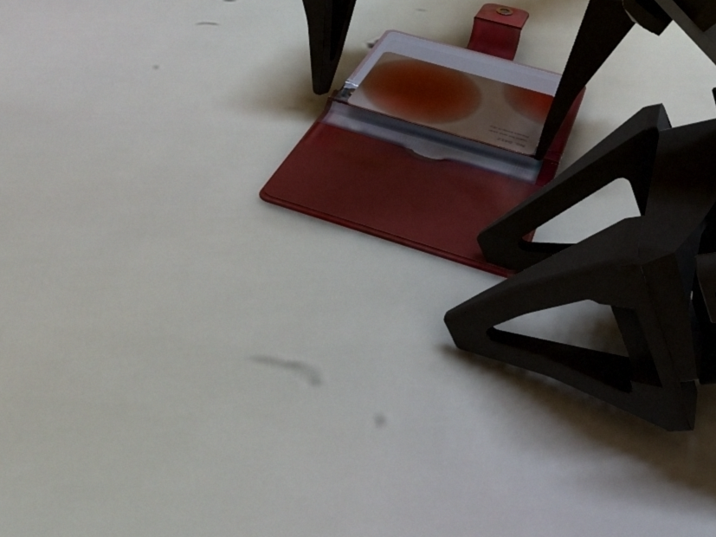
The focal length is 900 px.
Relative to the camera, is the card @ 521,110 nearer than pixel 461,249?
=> no
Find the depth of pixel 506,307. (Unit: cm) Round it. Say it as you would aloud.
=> twenty-eight centimetres
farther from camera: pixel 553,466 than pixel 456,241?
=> no
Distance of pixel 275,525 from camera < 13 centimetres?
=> no
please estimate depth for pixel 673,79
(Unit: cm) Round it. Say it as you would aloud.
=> forty-seven centimetres
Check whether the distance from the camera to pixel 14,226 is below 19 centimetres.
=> no
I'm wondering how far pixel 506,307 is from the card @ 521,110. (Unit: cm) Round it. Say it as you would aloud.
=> sixteen centimetres
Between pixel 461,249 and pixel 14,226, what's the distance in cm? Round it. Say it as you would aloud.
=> seventeen centimetres
